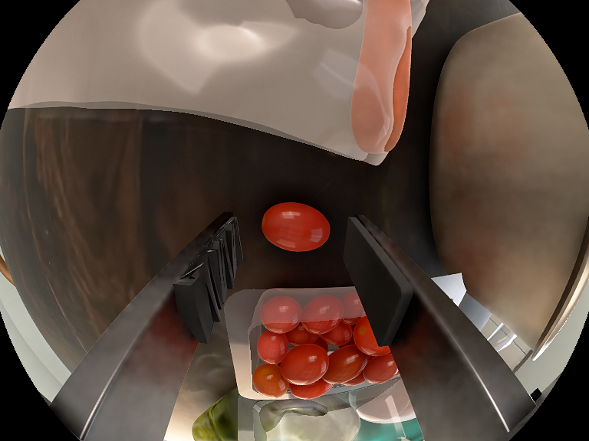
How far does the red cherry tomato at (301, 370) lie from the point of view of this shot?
approx. 0.093 m
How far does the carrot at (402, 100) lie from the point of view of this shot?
approx. 0.068 m
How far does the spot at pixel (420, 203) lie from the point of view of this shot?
approx. 0.117 m
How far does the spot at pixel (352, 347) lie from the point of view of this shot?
approx. 0.110 m
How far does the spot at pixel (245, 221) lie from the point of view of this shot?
approx. 0.107 m
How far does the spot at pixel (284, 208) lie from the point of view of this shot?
approx. 0.090 m
